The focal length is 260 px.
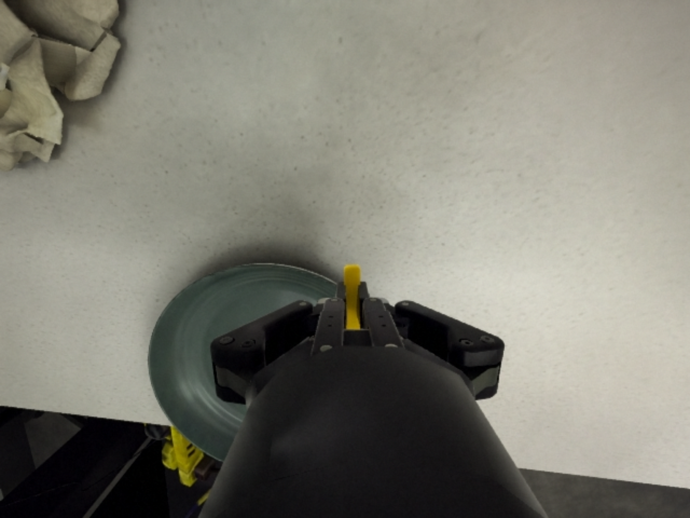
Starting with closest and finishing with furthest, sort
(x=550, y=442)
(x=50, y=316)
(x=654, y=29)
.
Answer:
(x=654, y=29) < (x=50, y=316) < (x=550, y=442)

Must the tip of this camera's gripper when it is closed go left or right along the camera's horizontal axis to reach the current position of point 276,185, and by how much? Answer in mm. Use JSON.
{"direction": "left", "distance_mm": 70}

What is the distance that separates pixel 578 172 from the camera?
23.5cm

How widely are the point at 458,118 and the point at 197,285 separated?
0.28 metres

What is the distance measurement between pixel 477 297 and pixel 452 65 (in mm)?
214

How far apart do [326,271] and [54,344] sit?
329mm

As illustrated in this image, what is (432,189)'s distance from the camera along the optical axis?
24.3 cm

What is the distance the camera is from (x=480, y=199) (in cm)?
24.4

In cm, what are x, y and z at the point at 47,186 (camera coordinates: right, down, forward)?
(-28.8, -7.1, 25.1)

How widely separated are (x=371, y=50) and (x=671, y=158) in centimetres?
28.1

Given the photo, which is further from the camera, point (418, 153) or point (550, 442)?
point (550, 442)

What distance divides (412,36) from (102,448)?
148.4 centimetres

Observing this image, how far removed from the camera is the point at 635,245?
252 millimetres

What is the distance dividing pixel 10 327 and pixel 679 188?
2.308 ft

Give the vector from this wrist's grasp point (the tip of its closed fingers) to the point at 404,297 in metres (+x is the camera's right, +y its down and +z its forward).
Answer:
(0.058, 0.013, 0.069)

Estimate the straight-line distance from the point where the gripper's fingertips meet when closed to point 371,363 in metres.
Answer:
0.14

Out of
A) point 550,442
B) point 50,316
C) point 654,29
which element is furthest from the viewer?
point 550,442

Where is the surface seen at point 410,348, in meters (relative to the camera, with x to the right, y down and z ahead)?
(0.028, 0.038, 0.112)

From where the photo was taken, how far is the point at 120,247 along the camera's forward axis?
0.871ft

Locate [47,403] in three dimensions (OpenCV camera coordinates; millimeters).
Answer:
(-369, 179, 322)

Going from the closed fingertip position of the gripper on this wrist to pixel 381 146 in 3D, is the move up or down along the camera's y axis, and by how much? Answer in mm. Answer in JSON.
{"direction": "up", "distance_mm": 129}

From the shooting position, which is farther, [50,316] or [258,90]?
[50,316]

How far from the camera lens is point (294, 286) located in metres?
0.27

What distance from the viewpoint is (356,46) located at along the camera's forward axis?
0.21m

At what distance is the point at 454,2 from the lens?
0.20 m

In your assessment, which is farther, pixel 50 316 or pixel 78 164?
pixel 50 316

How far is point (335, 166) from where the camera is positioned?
240mm
